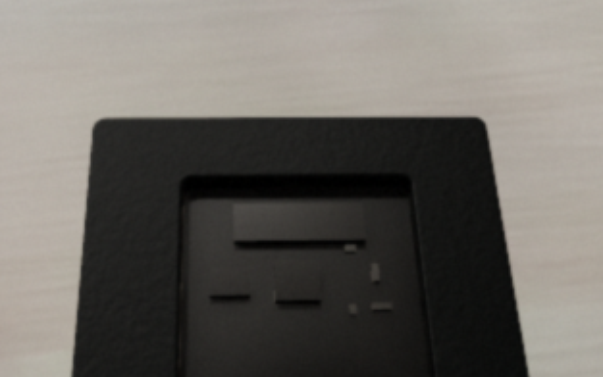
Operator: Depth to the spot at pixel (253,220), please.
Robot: Estimated at 4.2 inches.
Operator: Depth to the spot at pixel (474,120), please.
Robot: Estimated at 4.5 inches.
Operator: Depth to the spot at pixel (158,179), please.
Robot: Estimated at 4.2 inches.
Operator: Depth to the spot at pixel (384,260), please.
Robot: Estimated at 4.2 inches.
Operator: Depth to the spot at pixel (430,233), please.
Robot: Estimated at 4.1 inches.
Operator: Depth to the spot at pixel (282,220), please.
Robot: Estimated at 4.2 inches.
